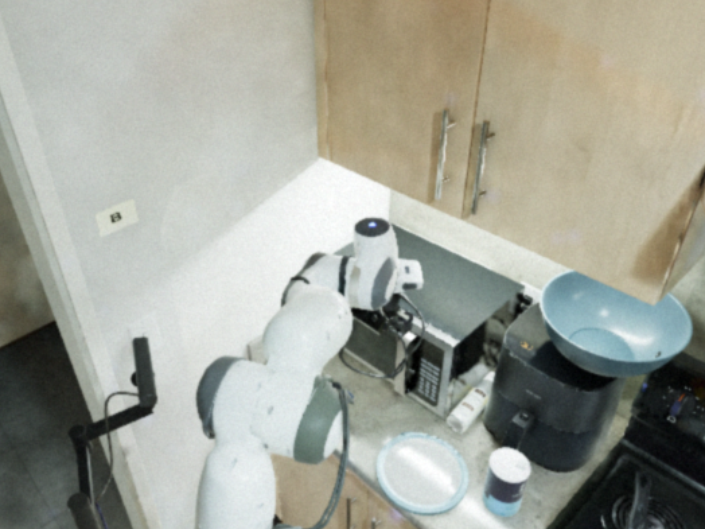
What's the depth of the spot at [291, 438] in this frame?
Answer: 0.80 m
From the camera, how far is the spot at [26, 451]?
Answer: 2.52 m
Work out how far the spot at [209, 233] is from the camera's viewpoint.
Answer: 1.43 m
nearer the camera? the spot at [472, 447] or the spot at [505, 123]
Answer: the spot at [505, 123]
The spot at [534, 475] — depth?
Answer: 1.51 m
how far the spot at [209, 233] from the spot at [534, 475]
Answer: 0.98 m
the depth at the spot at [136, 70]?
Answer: 1.12 m
